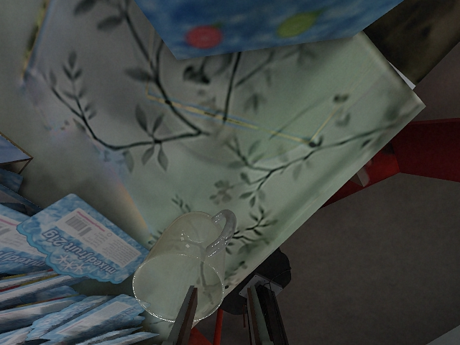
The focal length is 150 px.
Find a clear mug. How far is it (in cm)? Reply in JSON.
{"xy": [188, 262], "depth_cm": 20.7}
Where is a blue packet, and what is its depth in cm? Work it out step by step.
Pixel: (94, 238)
Edge pixels: (38, 212), (125, 279)
Apparent size = √((125 − 38)² + (279 − 212)²) = 110 px
Real size ≈ 14.5 cm
Depth = focal length × real size / apparent size = 150 × 14.5 / 110 = 19.8 cm
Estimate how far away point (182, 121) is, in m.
0.19
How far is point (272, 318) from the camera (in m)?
0.64
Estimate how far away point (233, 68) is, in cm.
17.1
